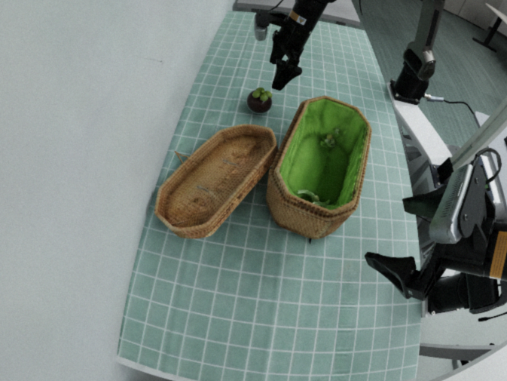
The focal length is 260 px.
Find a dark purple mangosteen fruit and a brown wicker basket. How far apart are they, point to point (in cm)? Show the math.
Dark purple mangosteen fruit: pixel (254, 99), depth ≈ 59.9 cm
Brown wicker basket: pixel (326, 151), depth ≈ 55.2 cm
Gap across the image ≈ 20.3 cm
Depth gap = 59.9 − 55.2 = 4.7 cm
Total distance = √(gap across the image² + depth gap²) = √(20.3² + 4.7²) = 20.8 cm
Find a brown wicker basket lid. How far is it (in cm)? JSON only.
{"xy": [215, 164], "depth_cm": 52.4}
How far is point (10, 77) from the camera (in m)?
0.141
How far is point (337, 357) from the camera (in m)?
0.347
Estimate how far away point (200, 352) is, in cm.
35.1
